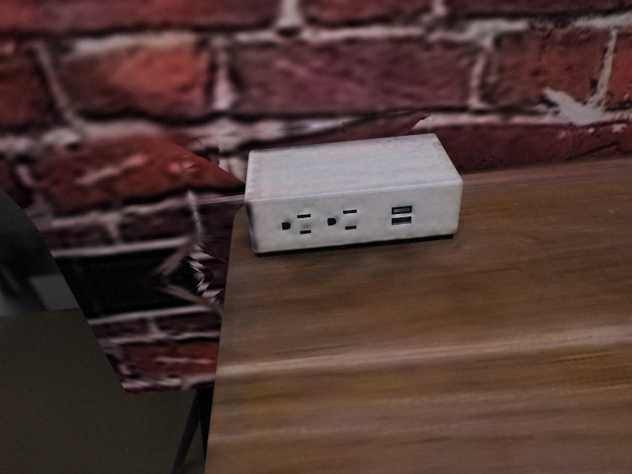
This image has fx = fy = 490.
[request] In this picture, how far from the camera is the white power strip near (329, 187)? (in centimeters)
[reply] 31.4 cm
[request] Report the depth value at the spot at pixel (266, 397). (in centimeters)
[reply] 25.3 cm
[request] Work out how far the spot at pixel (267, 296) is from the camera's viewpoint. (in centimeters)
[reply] 30.9 cm
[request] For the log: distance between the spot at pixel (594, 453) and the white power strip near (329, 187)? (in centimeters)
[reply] 19.7 cm
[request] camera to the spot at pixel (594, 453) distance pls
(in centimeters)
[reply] 21.9 cm
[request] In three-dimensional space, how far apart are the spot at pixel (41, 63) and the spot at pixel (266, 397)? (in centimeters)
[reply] 25.4 cm
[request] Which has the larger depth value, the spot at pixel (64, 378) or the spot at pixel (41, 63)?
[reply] The spot at pixel (64, 378)
